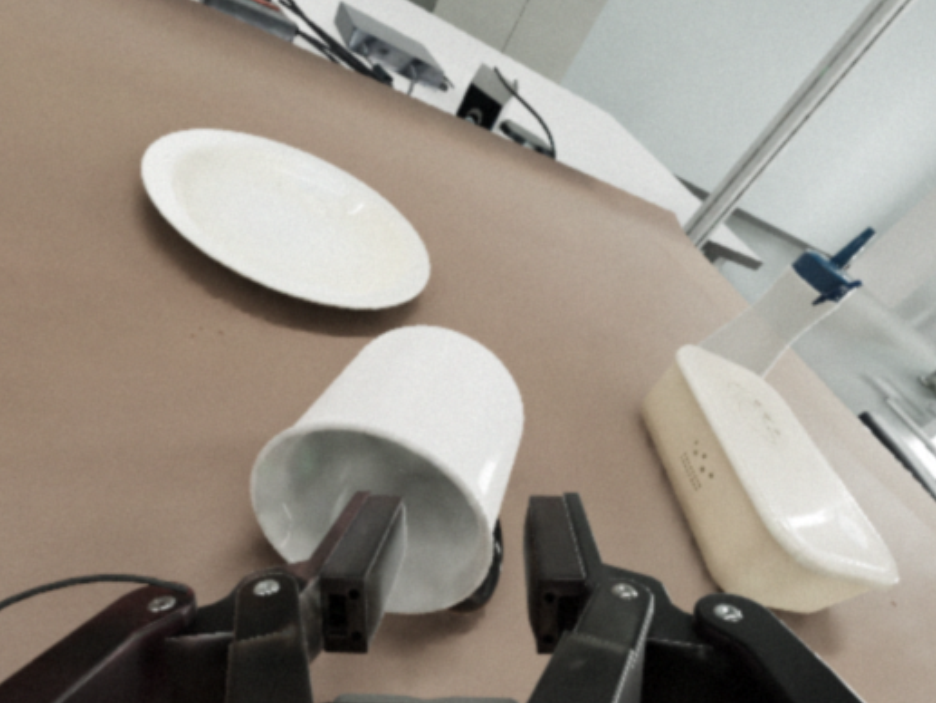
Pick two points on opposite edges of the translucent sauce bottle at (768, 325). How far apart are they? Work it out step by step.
True size ~ 5.1 cm
Opposite edges: (750, 306), (788, 346)
Size in the image = sqrt((788 - 750)**2 + (346 - 306)**2) = 55 px
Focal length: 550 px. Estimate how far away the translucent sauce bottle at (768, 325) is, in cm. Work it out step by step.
Distance = focal length * true size / size in the image = 550 * 5.1 / 55 = 51.0 cm
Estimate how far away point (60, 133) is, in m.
0.333
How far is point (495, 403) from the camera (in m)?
0.224
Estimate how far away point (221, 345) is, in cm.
28.5
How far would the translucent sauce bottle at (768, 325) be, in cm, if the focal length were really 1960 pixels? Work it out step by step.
Distance = focal length * true size / size in the image = 1960 * 5.1 / 55 = 181.7 cm
